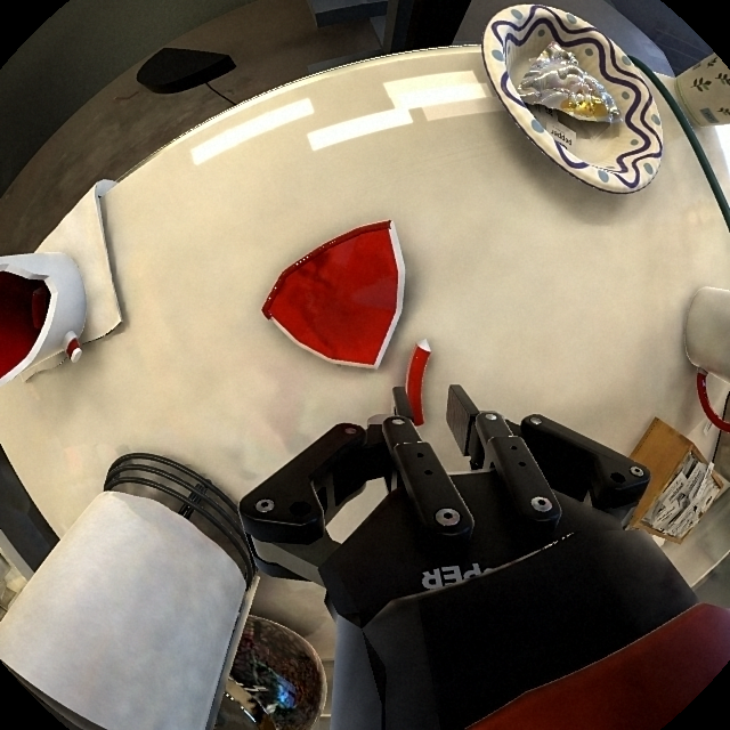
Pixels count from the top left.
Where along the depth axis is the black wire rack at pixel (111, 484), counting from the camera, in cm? 20.0 cm
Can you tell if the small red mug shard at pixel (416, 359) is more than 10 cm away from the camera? yes
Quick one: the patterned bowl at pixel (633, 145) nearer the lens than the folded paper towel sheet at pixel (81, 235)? yes
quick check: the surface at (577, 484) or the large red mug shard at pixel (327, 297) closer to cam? the surface at (577, 484)
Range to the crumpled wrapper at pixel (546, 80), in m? 0.125 m
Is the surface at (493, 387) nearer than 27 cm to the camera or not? yes
